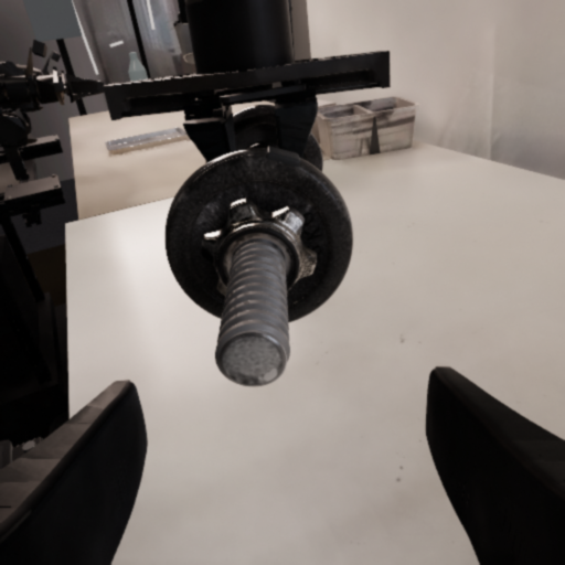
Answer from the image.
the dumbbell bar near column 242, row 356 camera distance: 14.8 centimeters
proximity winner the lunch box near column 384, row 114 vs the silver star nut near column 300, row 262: The silver star nut
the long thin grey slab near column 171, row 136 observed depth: 140.5 centimeters
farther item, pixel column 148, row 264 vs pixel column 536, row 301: Pixel column 148, row 264
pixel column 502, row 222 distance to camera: 62.4 centimeters
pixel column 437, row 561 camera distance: 26.1 centimeters
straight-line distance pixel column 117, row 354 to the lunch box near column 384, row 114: 72.6 centimeters
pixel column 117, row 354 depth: 46.8 centimeters
